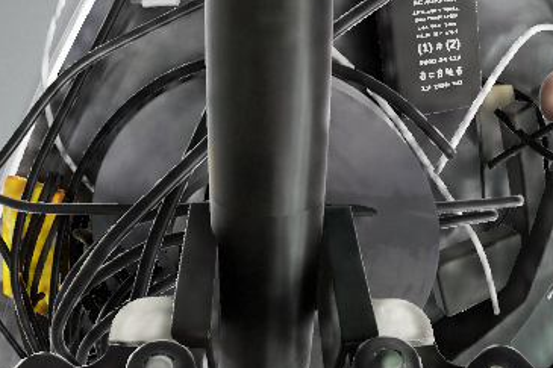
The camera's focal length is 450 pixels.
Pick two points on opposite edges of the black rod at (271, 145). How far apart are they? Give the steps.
Real size ≈ 2.3 cm
Opposite edges: (207, 145), (326, 145)
Size in the image = 326 - 207 = 119 px
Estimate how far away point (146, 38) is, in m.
0.23
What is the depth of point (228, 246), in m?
0.09
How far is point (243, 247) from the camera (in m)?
0.09
